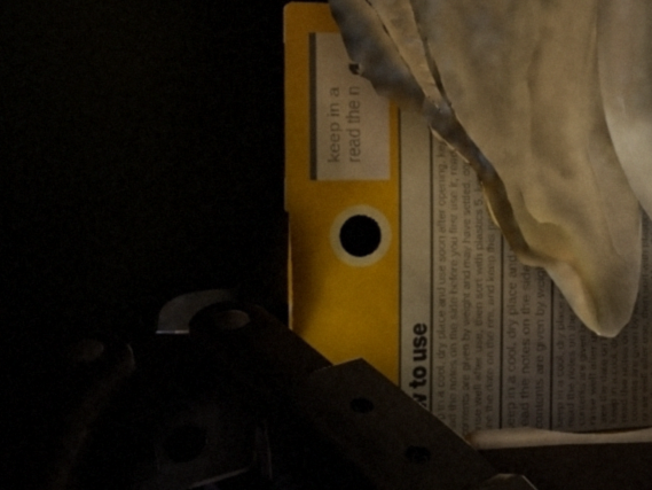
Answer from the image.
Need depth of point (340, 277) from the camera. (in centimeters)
The camera is 15.8 cm from point (340, 277).

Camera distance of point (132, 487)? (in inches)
Roughly 4.6 in from the viewpoint.

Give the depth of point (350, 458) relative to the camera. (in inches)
The depth is 3.5 in.

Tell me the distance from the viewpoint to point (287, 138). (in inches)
Point (287, 138) sits about 6.2 in away.

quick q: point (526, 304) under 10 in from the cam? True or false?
true

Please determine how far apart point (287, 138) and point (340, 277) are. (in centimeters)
Just about 2.5 cm.

